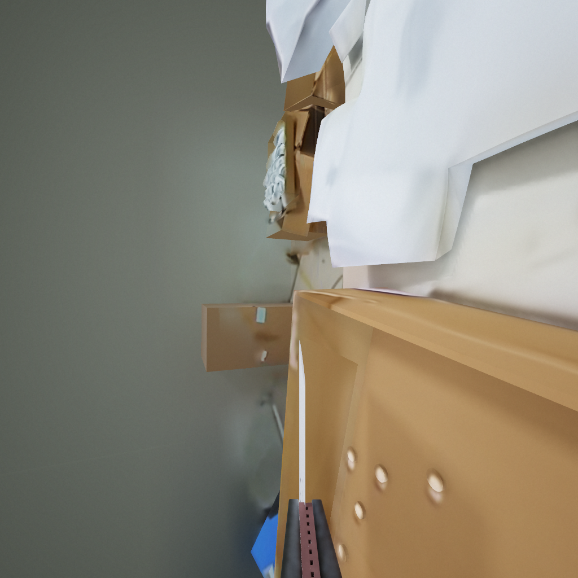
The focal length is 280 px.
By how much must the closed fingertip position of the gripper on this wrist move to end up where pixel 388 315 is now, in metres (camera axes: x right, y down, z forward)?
(0.050, -0.087, 0.043)

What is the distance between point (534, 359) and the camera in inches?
4.01

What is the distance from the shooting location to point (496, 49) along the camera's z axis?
0.391 feet

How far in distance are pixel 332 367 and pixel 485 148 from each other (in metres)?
0.19

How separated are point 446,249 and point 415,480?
0.16m

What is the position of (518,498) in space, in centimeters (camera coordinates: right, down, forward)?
(11.4, 10.5, 14.1)

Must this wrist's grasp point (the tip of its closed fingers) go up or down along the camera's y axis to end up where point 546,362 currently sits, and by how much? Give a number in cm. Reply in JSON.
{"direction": "up", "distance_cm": 7.6}

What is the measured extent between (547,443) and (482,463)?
0.04 m

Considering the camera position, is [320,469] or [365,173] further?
[320,469]

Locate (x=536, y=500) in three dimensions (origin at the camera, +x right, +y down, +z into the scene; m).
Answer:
(0.117, 0.100, 0.134)

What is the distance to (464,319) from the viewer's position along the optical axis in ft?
0.49

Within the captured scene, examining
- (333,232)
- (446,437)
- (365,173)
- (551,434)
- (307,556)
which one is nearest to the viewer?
(307,556)

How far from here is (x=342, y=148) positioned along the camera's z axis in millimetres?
246

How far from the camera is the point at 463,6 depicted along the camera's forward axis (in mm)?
121

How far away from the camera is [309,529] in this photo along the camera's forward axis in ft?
0.35

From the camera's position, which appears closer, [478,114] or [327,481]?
[478,114]

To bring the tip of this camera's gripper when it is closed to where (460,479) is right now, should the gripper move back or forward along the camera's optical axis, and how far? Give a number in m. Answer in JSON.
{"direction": "forward", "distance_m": 0.049}

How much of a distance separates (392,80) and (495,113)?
0.07 m

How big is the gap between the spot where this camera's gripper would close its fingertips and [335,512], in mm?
224

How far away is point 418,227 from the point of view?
18.6 cm

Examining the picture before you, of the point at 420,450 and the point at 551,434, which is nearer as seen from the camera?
the point at 551,434

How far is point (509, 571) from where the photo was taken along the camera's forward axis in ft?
0.47

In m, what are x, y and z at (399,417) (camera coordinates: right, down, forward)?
(0.085, 0.099, 0.217)

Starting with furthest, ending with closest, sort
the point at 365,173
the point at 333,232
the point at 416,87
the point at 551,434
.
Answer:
the point at 333,232
the point at 365,173
the point at 416,87
the point at 551,434

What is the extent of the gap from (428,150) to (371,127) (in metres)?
0.05

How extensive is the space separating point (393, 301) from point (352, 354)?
0.260 feet

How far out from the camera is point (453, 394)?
17.5cm
